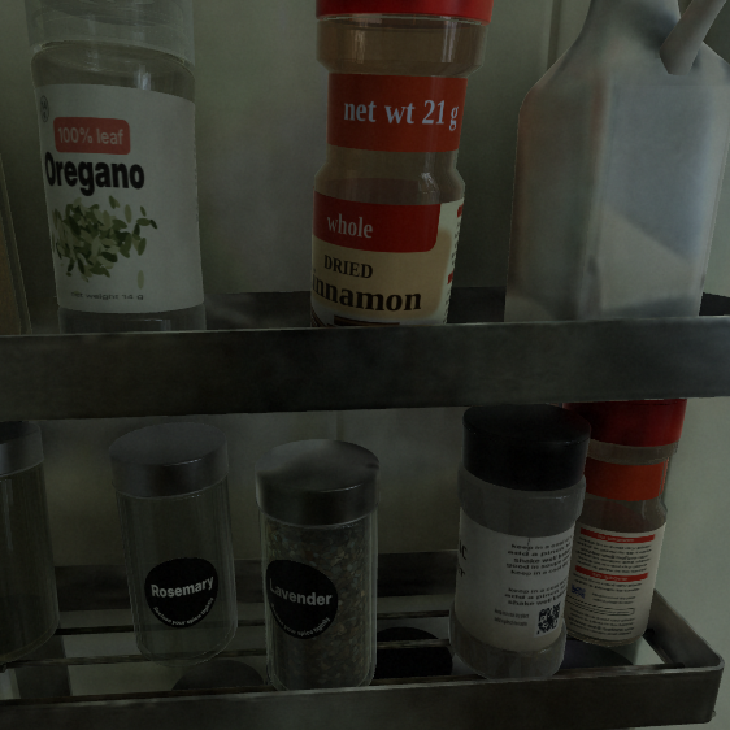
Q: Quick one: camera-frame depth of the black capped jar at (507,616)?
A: 20.8 cm.
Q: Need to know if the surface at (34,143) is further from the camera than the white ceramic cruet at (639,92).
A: Yep.
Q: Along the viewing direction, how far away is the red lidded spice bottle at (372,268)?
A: 15.6 cm.
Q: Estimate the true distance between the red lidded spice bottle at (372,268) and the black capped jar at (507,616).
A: 14.0 cm.
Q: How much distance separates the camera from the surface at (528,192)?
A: 18.8 cm.
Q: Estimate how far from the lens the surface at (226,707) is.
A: 18.6 cm.
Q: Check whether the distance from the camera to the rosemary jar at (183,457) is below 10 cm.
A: Nope.
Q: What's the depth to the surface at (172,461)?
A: 19.5 cm.
